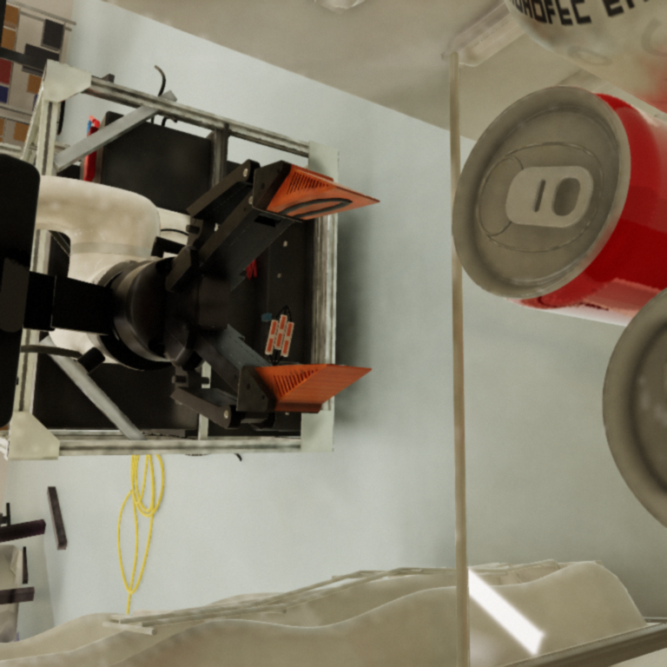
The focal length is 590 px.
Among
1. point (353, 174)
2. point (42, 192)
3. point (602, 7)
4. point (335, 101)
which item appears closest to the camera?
point (602, 7)

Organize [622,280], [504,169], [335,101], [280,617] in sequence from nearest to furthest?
[622,280] → [504,169] → [280,617] → [335,101]

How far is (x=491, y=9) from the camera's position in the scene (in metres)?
0.308

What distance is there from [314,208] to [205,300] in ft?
0.373

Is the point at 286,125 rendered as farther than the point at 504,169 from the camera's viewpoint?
Yes

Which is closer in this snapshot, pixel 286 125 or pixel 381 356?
pixel 381 356

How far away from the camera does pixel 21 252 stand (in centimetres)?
35.4

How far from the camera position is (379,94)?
39.0 centimetres

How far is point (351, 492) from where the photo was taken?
1098 millimetres

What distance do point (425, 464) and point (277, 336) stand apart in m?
0.505

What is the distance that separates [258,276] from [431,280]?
0.324 metres

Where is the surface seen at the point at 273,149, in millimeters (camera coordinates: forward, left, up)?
(1563, 159, 485)

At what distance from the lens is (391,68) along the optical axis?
1.188ft

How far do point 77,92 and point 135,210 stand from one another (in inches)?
18.08

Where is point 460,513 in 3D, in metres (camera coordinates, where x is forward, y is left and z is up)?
(0.286, -0.061, -0.087)

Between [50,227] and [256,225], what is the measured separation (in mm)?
254

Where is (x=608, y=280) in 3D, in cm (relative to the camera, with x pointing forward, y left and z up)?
(13.8, -6.4, 1.2)

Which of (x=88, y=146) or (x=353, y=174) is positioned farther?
(x=353, y=174)

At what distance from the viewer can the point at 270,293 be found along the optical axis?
3.479 feet

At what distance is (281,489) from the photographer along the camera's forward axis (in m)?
1.328

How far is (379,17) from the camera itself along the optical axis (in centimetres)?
31.8

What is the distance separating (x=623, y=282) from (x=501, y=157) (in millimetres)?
47

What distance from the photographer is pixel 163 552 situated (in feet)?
6.505
